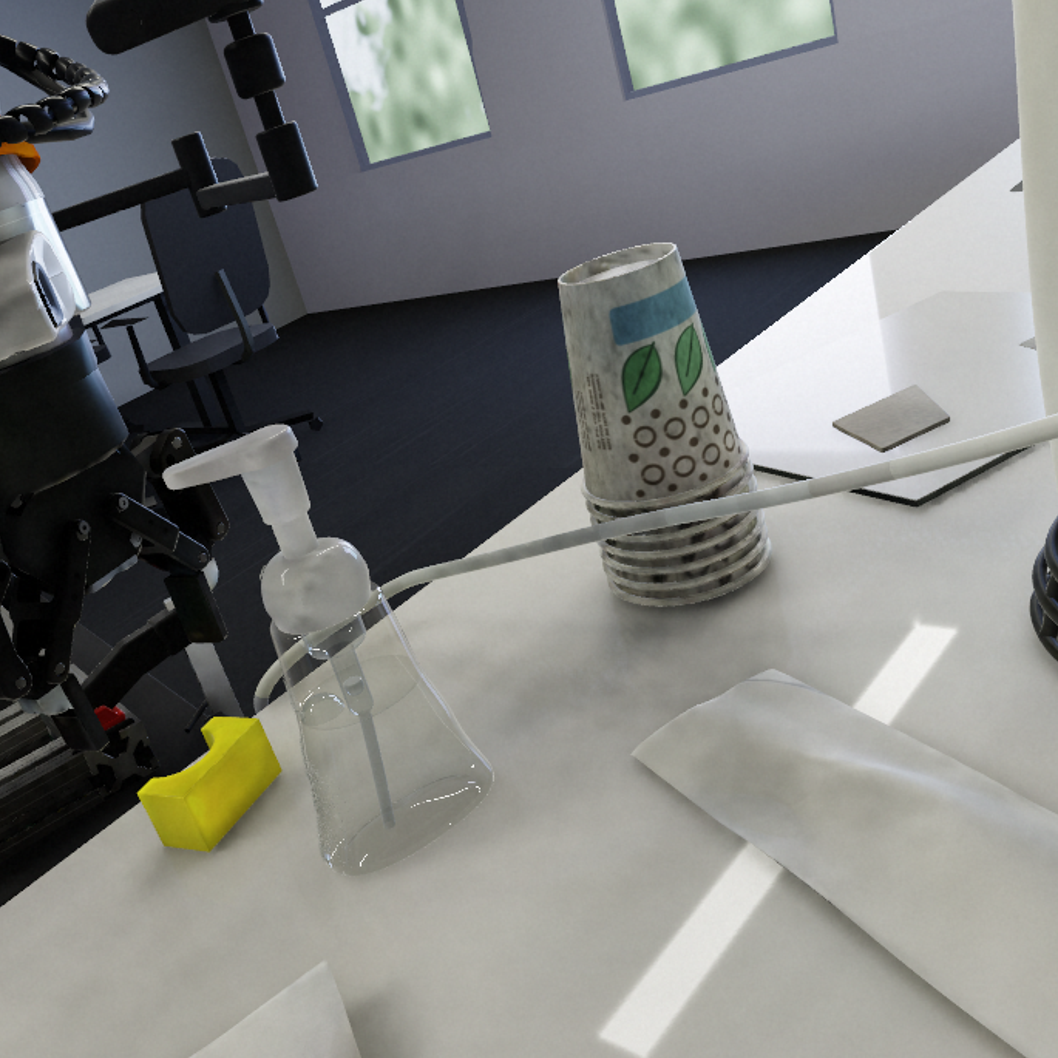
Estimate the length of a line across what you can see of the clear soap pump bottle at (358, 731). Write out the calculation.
Physical size ≈ 6.3 cm
Endpoints: (301, 754), (444, 699)
Size in the image = √((444 - 301)² + (754 - 699)²) = 153 px
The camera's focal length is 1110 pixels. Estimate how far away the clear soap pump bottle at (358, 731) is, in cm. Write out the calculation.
Distance = focal length × physical size / size in the image = 1110 × 6.3 / 153 = 45.7 cm
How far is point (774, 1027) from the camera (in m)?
0.332
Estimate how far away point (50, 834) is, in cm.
63.8
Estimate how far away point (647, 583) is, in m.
0.577
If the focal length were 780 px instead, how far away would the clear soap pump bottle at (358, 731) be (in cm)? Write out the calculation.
Distance = focal length × physical size / size in the image = 780 × 6.3 / 153 = 32.1 cm
